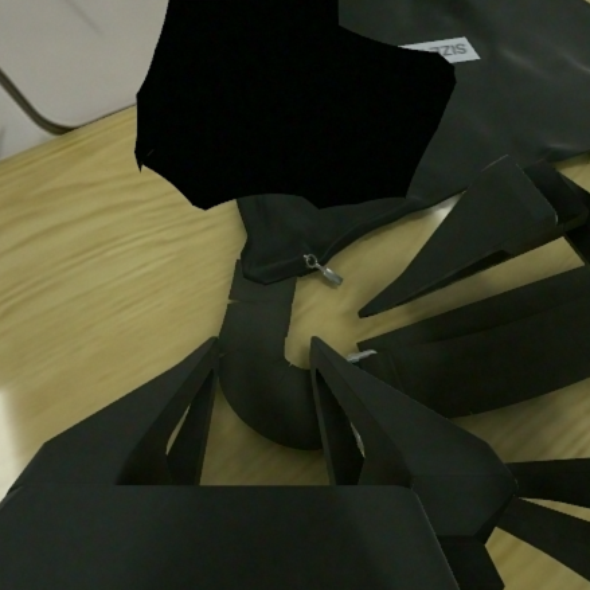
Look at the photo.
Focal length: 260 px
closer_to_gripper pixel <148, 188> vs pixel <414, 27>: pixel <148, 188>
L/R of pixel <127, 204> w.r.t. gripper: left
jaw tips to pixel <127, 204> forward along the tool axis (inches): 3.5
